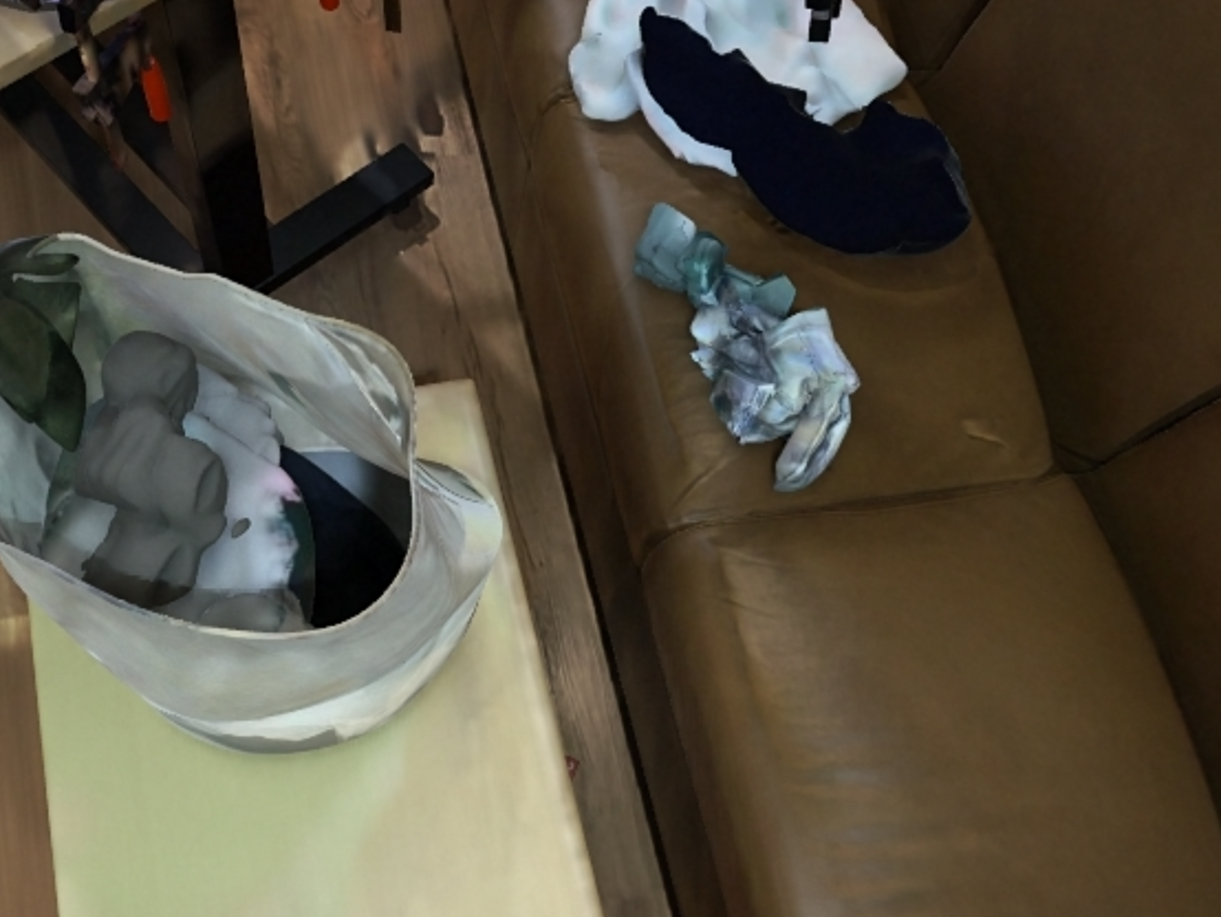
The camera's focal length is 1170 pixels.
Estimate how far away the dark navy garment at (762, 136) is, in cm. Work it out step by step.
Real span ≈ 40.5 cm
Endpoints: (648, 90), (971, 220)
Span in pixels = √((971 − 648)² + (220 − 90)²) = 348 px
Depth = focal length × real span ÷ span in pixels = 1170 × 40.5 ÷ 348 = 136.2 cm
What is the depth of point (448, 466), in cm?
125.3
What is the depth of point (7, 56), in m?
1.051
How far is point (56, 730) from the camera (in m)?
1.134
